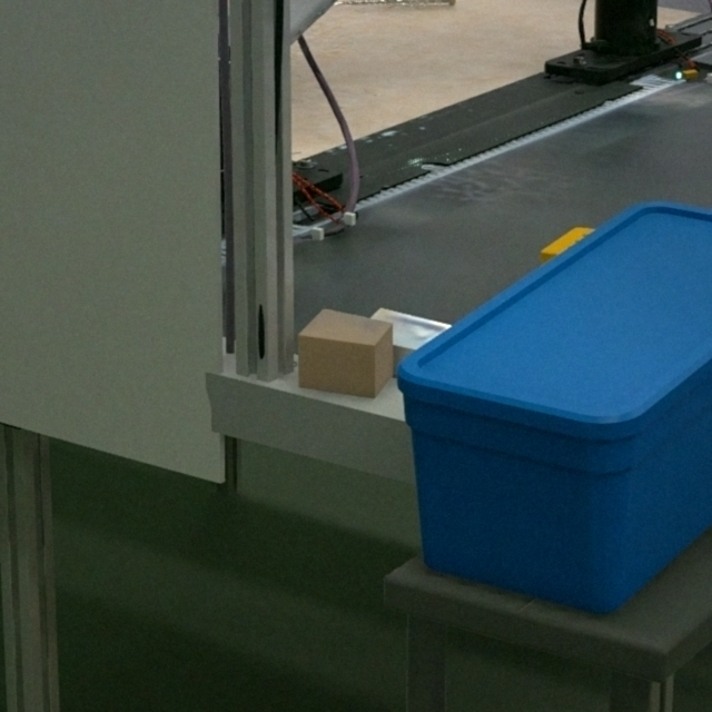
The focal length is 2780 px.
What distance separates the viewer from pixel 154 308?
6.418 feet

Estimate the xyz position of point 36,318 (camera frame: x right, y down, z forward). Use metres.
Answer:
(-0.233, -0.027, 2.026)

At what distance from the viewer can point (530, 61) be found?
2789mm

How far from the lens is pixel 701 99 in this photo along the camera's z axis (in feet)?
8.659

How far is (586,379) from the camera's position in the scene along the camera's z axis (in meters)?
1.591

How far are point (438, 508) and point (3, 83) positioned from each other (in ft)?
1.782

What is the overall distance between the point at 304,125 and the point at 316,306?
52.2 centimetres

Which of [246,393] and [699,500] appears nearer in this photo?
[699,500]

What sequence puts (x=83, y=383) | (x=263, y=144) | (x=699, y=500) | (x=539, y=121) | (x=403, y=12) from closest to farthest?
1. (x=699, y=500)
2. (x=263, y=144)
3. (x=83, y=383)
4. (x=539, y=121)
5. (x=403, y=12)

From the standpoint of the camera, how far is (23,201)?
2001 millimetres

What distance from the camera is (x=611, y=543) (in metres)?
1.575

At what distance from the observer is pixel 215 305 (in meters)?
1.922

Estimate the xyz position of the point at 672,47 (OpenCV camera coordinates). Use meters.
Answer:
(0.315, -0.308, 2.772)

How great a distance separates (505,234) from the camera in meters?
2.242

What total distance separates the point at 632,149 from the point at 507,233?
0.275 metres

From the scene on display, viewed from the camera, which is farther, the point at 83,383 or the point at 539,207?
the point at 539,207

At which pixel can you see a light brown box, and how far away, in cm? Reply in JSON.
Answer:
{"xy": [353, 369], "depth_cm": 189.0}

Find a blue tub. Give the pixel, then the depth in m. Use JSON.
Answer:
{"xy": [556, 376], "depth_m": 1.596}

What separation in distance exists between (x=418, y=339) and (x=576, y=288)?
0.784ft
